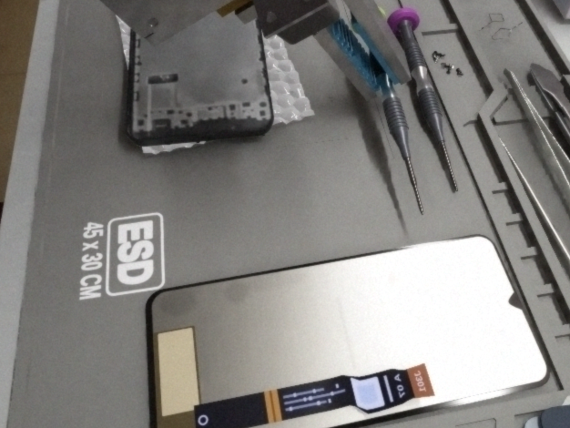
<question>What distance separates the green-capped screwdriver at pixel column 391, row 115 from the camera, in cm? Return JSON.</question>
<answer>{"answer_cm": 28.1}</answer>
<question>Guess how far point column 15, row 166 is from the lens. [cm] Return JSON.</question>
<answer>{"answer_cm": 30.0}</answer>
<question>In this picture, how far from the camera is the phone screen at pixel column 416, row 360, in cm? Return JSON.</question>
<answer>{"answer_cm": 23.7}</answer>
<question>The steel tweezers at pixel column 540, row 130 closer than 20 centimeters to the lens? Return JSON.</question>
<answer>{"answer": false}</answer>
<question>So how far away from us is point column 536, row 70 in this picture, in cm? Return JSON.</question>
<answer>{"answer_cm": 32.3}</answer>
<question>What is the distance between point column 15, row 166 and the steel tweezers at pixel column 540, row 130, measured point to point, in cm? Return JSON.</question>
<answer>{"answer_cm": 27.0}</answer>
